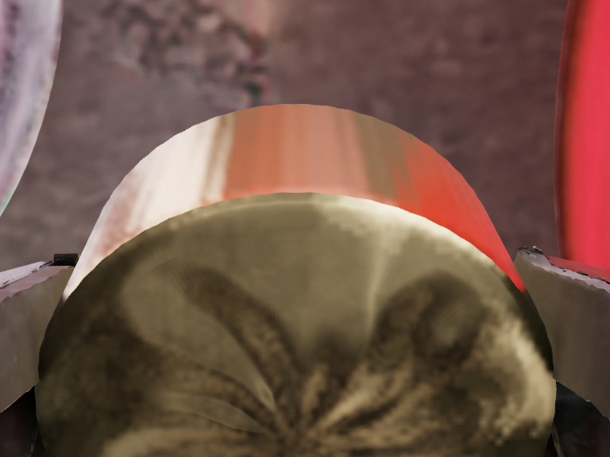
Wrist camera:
Depth to the point at (366,426), please. -> The point at (366,426) lies at roughly 7.6 centimetres from the camera.
I'd like the distance from the camera to the point at (323,185). -> Measured from the camera, the point at (323,185) is 6.9 centimetres away.
Say the depth of the point at (318,391). -> The depth of the point at (318,391) is 7.4 centimetres.
So how far away from us is the point at (485,432) in this picture? -> Along the camera's viewing axis, the point at (485,432) is 7.8 centimetres out.
How much distance lies between the point at (366,426) and the point at (256,275), point to point? -> Straight-line distance, the point at (366,426) to the point at (256,275): 1.8 centimetres.
At what distance from the camera does the point at (584,298) appear? -> From the lens, the point at (584,298) is about 6.9 centimetres away.
